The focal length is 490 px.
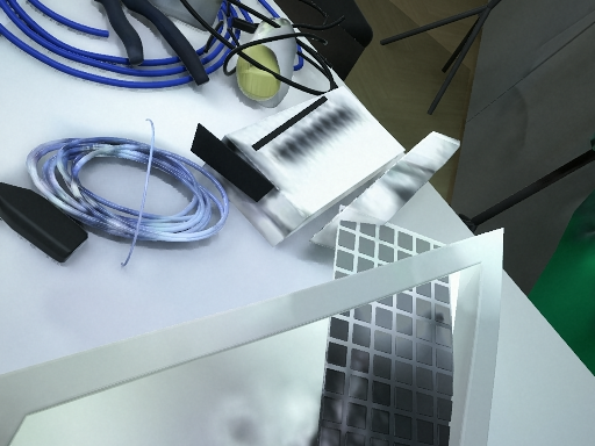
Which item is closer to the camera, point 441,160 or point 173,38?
point 173,38

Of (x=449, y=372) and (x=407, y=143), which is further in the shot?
(x=407, y=143)

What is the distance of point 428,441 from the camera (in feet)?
1.157

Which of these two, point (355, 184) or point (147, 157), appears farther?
point (355, 184)

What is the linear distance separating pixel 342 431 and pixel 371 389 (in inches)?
1.51

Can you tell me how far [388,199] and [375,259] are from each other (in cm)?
6.0

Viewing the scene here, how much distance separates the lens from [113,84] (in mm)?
416

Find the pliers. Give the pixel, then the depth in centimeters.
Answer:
[165, 26], 45.7 centimeters

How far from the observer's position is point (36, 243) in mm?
322

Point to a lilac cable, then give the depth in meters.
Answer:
(152, 229), 0.360 meters

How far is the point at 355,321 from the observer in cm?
37.3

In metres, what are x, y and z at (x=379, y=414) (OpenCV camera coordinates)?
(0.058, 0.136, 0.346)

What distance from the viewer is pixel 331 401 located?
33.5cm

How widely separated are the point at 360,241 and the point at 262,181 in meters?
0.096

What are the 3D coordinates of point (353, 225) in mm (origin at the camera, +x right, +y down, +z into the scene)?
(47, 2, 411)

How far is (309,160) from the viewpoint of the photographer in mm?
426

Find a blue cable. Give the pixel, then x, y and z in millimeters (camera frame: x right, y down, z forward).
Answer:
(92, 59), at (-174, -139, 414)

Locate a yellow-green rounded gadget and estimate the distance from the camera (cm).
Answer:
[248, 74], 46.4 cm

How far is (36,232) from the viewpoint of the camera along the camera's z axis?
31.8 cm

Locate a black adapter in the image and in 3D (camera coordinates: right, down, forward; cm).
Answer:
(23, 211), at (-17.9, -0.7, 31.8)

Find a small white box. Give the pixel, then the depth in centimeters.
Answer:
(258, 163), 39.4 centimeters

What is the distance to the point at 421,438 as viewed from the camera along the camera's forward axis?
13.84 inches

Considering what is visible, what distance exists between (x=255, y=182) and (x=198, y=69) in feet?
0.447
